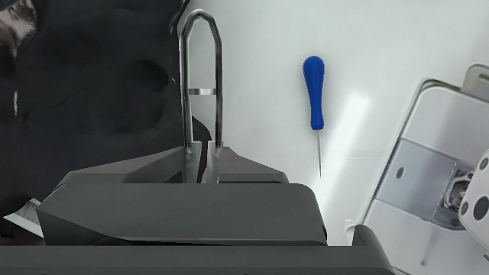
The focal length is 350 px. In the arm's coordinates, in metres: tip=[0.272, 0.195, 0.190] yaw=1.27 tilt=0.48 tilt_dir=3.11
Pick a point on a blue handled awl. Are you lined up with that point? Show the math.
Blue handled awl: at (312, 71)
Spot straight below the gripper: (250, 150)
Offset right in the image ≈ 0.062 m
Offset up in the image ≈ 0.075 m
Image right, in the arm's axes = (cos(yaw), sin(yaw)) = (cos(1.27), sin(1.27)) = (0.296, 0.955)
Image up, in the arm's axes = (-sin(yaw), cos(yaw)) = (-0.955, 0.296)
Move = offset right × image right + offset up × image up = 0.062 × (0.296, 0.955) + 0.075 × (-0.955, 0.296) = (-0.053, 0.081) m
Goal = tip + move = (0.272, 0.195) + (-0.053, 0.081) = (0.219, 0.276) m
Length of the move = √((-0.053)² + 0.081²) = 0.097 m
Lined up (within 0.02 m)? 0.097 ≥ 0.02, so no
